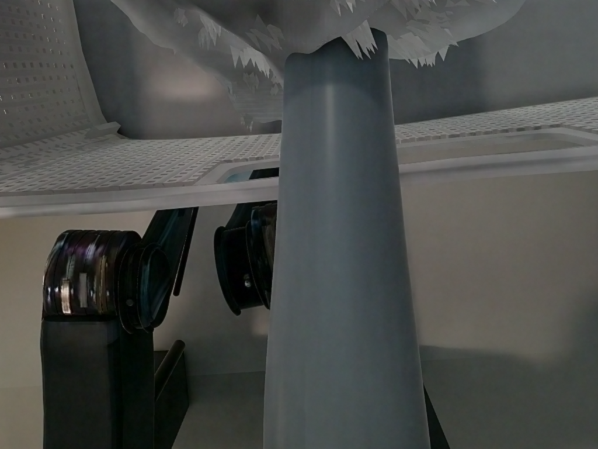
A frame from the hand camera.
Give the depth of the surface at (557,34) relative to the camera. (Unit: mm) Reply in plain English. About 218 mm from the camera.
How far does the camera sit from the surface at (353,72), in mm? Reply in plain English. Its depth is about 76 mm.
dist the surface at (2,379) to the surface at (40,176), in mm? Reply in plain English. Approximately 1206 mm.
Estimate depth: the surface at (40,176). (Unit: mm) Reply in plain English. Estimated at 150 mm.
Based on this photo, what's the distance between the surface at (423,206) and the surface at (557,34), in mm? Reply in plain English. Around 805 mm, point to point.
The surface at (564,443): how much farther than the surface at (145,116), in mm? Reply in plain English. The surface at (564,443) is farther by 895 mm.
